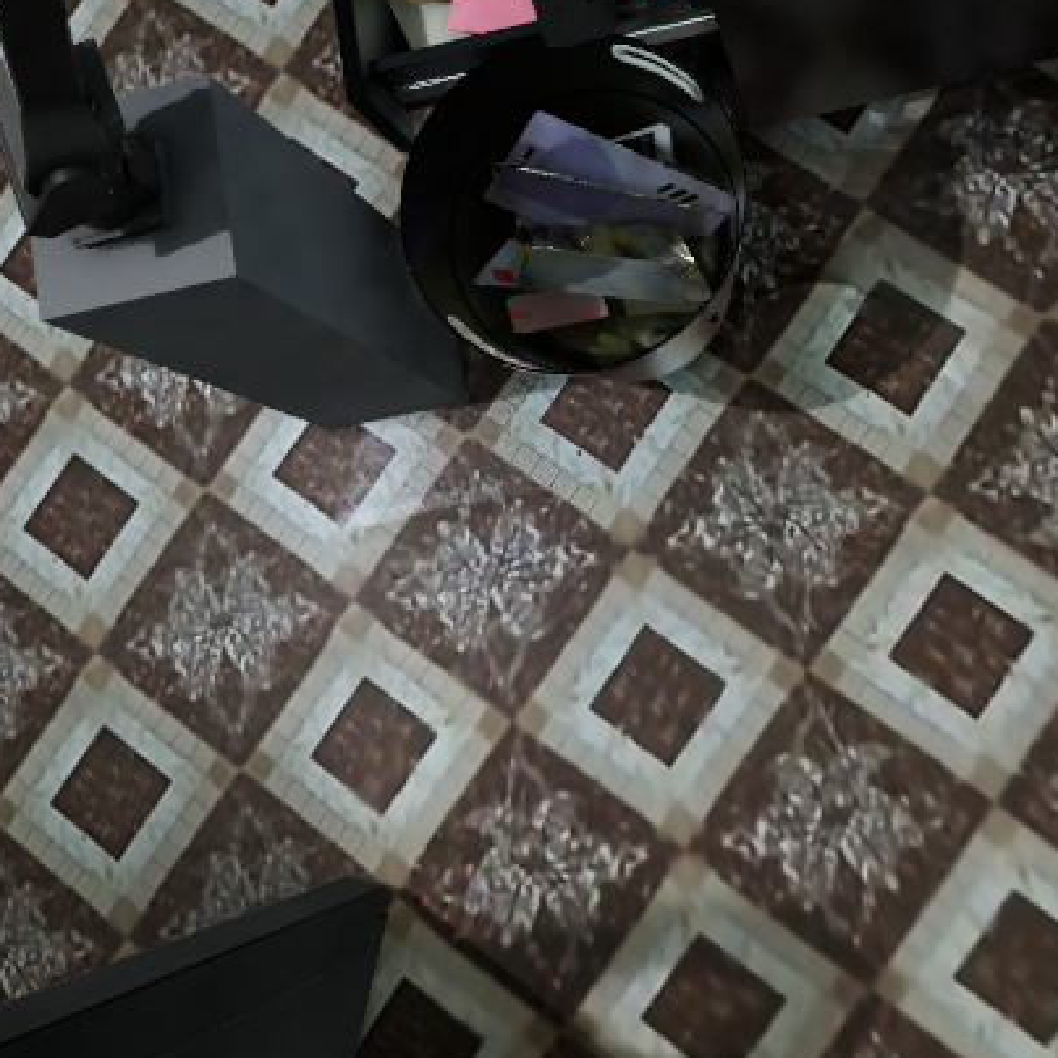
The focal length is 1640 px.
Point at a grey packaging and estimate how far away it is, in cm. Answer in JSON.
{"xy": [566, 271], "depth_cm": 137.3}
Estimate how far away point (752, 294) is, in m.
1.537
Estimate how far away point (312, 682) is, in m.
1.564
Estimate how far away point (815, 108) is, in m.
1.496
